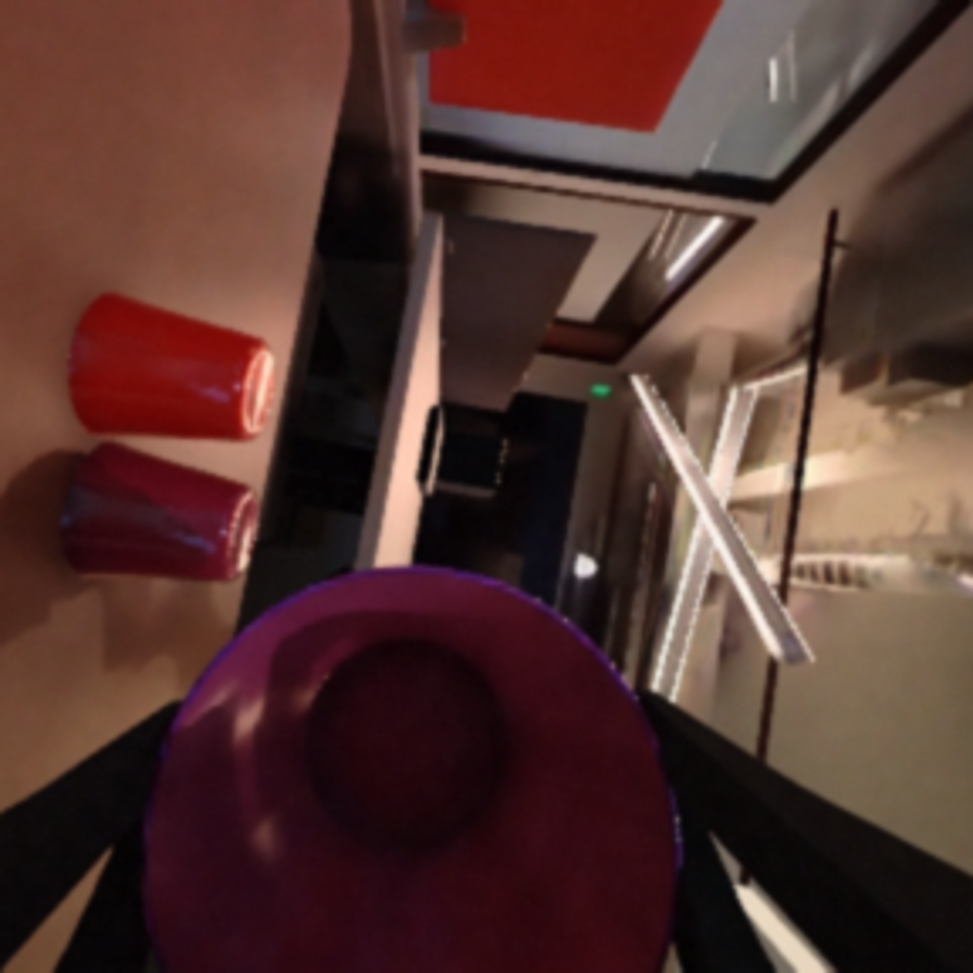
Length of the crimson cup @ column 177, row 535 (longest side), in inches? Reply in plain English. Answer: The actual length of the crimson cup @ column 177, row 535 is close to 3.8 in.
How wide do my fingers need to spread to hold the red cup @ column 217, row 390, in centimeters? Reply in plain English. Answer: Measured across, the red cup @ column 217, row 390 comes to 6.4 cm.
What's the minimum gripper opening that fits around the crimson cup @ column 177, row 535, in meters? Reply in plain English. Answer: In reality, the crimson cup @ column 177, row 535 is 0.063 m wide.
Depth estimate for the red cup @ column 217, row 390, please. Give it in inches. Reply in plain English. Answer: In this image, the depth of the red cup @ column 217, row 390 is roughly 12.2 in.
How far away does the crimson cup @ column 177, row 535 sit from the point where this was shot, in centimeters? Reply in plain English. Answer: The camera sees the crimson cup @ column 177, row 535 at a depth of 32.5 cm.
